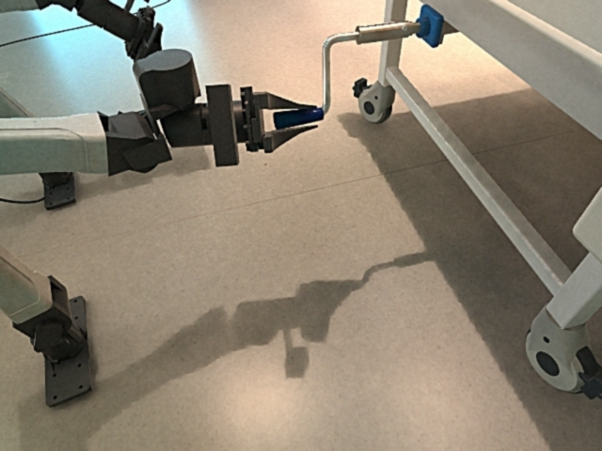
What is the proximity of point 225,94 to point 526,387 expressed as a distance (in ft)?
2.065

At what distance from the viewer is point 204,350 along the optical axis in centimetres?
70.0

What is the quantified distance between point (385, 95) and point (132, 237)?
0.714 meters

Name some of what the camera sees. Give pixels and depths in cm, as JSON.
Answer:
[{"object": "white hospital bed", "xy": [561, 364], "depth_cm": 57.7}, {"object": "blue handled bed crank", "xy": [375, 31], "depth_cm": 55.4}]

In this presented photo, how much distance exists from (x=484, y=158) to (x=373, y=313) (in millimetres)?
547

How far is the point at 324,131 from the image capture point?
1124 mm

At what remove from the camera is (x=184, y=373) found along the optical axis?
0.675m

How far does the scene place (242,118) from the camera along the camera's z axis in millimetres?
514

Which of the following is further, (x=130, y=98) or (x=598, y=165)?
(x=130, y=98)

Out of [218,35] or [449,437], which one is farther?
[218,35]

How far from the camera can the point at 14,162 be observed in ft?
1.452

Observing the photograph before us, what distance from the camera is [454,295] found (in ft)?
2.458

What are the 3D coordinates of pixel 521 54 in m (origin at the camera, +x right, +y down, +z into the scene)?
(0.236, -0.183, 0.424)

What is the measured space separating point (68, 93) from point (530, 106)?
4.830ft

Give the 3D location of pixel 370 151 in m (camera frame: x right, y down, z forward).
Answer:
(0.183, -0.196, 1.051)

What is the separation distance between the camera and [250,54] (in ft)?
4.812

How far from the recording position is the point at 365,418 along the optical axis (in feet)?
2.011

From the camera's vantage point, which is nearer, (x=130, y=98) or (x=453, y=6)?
(x=453, y=6)
